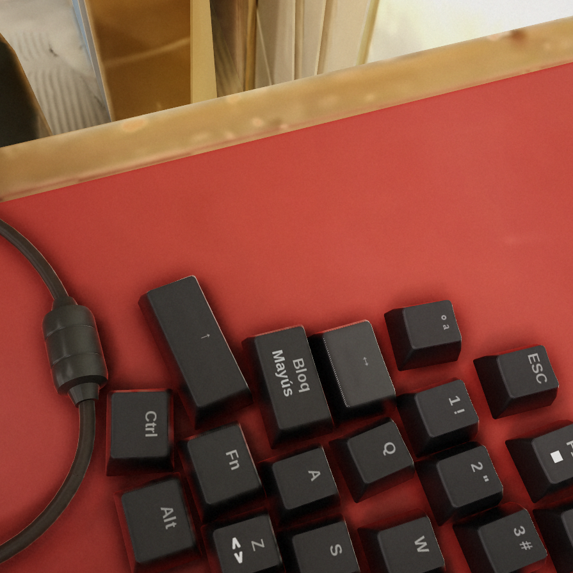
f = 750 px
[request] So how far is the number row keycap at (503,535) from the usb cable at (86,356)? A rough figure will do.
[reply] Roughly 12cm.
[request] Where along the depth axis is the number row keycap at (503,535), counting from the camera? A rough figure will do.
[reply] Roughly 19cm.
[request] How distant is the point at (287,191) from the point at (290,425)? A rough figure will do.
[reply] Roughly 8cm.
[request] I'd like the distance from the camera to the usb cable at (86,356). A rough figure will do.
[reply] Roughly 20cm.
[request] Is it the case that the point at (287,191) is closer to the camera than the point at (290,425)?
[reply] Nope.
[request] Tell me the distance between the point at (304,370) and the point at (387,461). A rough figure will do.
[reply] Roughly 3cm.
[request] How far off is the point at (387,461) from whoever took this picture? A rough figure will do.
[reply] Roughly 20cm.
